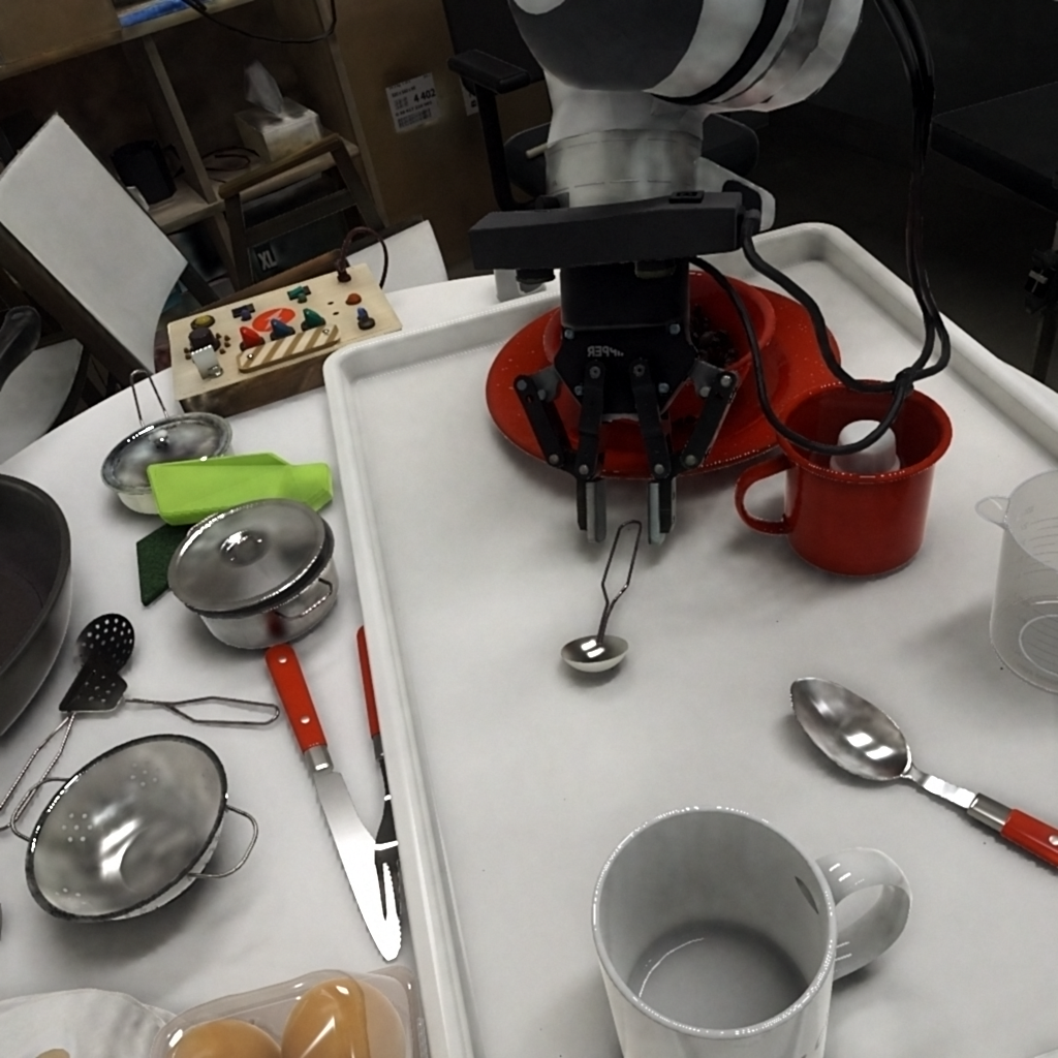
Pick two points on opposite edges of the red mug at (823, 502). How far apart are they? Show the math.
Real size ≈ 10.6 cm
Edges: (748, 525), (935, 470)
Size in the image = √((935 − 748)² + (525 − 470)²) = 195 px
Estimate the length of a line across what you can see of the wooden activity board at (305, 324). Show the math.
Real size ≈ 21.2 cm
Edges: (173, 392), (384, 284)
Size in the image = √((384 − 173)² + (392 − 284)²) = 237 px
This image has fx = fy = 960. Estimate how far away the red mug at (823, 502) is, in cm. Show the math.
Depth = focal length × real size / size in the image = 960 × 10.6 / 195 = 52.2 cm
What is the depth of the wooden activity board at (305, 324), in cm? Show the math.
Depth = focal length × real size / size in the image = 960 × 21.2 / 237 = 85.9 cm
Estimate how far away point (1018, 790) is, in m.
0.436
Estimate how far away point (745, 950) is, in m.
0.397
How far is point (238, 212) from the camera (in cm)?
170.4
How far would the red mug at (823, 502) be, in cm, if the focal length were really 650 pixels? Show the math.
Depth = focal length × real size / size in the image = 650 × 10.6 / 195 = 35.3 cm
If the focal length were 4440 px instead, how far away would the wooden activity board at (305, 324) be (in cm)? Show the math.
Depth = focal length × real size / size in the image = 4440 × 21.2 / 237 = 397.2 cm
